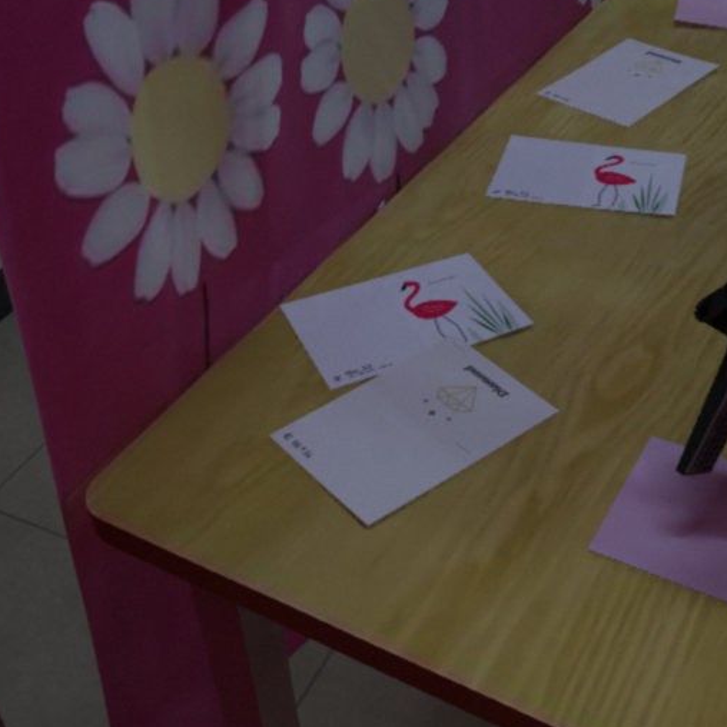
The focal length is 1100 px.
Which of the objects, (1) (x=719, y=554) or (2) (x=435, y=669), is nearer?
(2) (x=435, y=669)

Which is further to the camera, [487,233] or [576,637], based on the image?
[487,233]

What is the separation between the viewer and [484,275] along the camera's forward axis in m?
0.746

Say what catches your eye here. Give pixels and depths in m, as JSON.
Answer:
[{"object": "white flamingo card", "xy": [361, 347], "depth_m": 0.695}, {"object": "white diamond card", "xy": [450, 399], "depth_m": 0.650}]

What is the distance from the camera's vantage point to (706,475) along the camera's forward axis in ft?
1.936

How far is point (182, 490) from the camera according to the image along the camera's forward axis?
60.8 cm

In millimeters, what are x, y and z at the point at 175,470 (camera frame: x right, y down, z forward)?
(-105, 60, 620)

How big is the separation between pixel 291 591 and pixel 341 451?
10.1 cm

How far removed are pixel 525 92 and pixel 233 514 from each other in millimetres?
526

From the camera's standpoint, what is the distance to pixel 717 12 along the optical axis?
106.1 centimetres

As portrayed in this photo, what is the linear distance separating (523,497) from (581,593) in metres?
0.070

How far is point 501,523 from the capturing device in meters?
0.575

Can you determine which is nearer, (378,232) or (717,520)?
(717,520)

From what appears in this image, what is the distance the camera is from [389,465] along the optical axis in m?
0.611

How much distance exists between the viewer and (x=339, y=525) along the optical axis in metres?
0.580

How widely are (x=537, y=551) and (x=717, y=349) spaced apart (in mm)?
202

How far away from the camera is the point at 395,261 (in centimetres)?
76.8

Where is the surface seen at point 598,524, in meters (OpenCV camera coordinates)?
(0.123, 0.084, 0.570)
